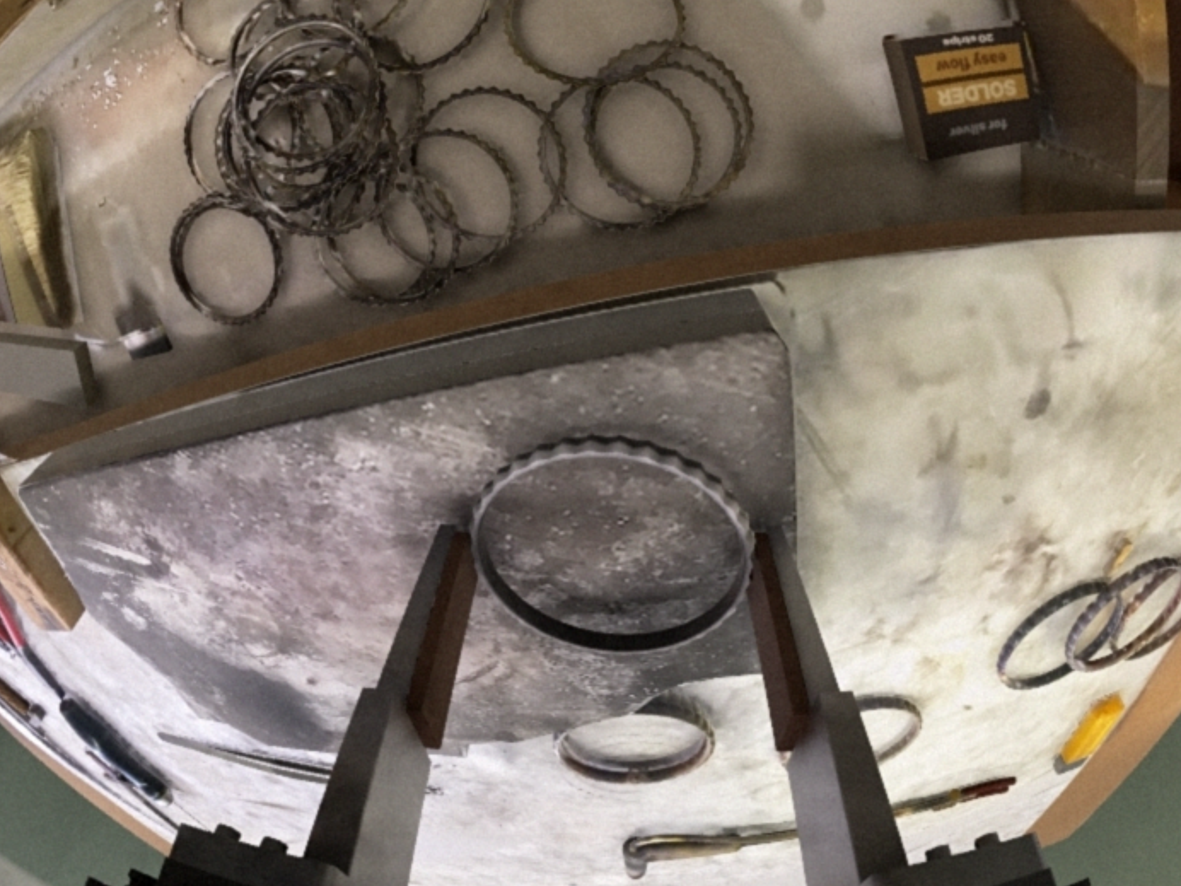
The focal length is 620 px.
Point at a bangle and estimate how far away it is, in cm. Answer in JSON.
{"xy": [552, 125], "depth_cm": 22.8}
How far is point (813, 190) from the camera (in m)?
0.25
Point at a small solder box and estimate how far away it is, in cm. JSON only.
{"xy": [951, 77], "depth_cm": 20.0}
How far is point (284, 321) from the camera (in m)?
0.28
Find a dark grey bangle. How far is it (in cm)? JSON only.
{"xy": [584, 639], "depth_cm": 14.7}
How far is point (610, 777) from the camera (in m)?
0.23
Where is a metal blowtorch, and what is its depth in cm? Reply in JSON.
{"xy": [703, 844], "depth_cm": 28.5}
